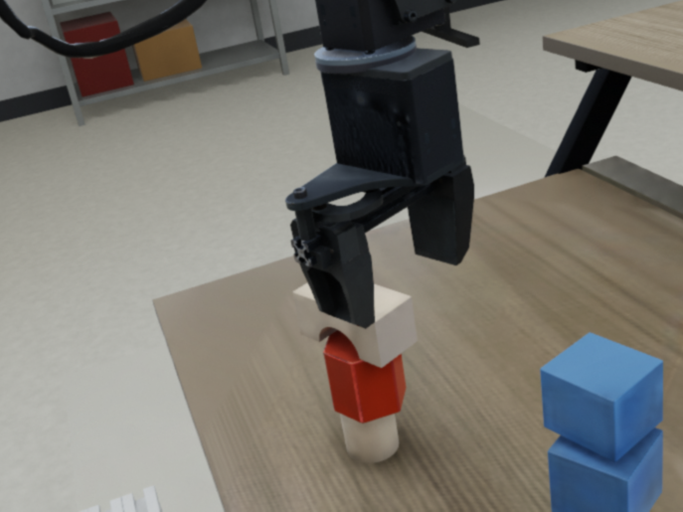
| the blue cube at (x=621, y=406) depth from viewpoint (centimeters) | 28.5 |
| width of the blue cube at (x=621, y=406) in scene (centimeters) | 4.6 |
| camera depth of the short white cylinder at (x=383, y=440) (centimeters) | 48.1 |
